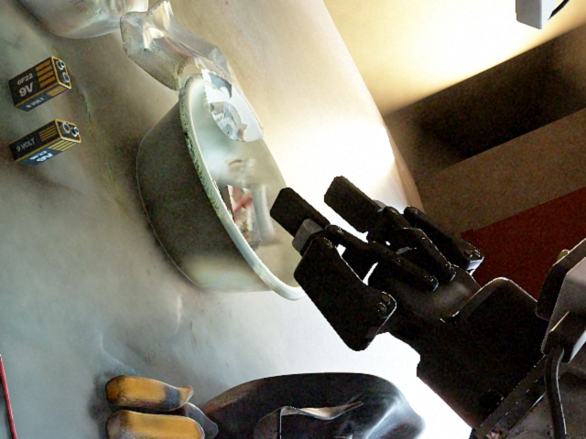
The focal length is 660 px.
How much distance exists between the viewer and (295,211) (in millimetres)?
387

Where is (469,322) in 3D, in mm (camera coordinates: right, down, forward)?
(90, 52, 335)

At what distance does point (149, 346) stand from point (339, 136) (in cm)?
150.6

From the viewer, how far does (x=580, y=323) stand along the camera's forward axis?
242 millimetres

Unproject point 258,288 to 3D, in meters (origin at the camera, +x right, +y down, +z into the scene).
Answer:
(-0.035, 0.071, 0.679)

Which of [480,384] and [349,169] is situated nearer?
[480,384]

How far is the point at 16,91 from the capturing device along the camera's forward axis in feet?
1.73

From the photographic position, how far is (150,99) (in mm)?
789

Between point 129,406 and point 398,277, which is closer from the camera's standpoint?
point 398,277

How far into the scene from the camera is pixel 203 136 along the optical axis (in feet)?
2.62

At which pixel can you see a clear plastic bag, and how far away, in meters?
(159, 46), 0.655 meters

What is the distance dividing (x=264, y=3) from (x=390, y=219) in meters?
1.45

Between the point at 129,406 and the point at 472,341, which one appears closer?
the point at 472,341

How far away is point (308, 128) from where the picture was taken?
1.61 m

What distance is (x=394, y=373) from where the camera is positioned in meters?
1.40

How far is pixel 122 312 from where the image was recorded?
55.2 cm

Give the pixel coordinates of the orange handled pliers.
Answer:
(175,418)

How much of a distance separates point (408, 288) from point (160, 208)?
34.5 cm

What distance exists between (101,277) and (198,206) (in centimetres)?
11.8
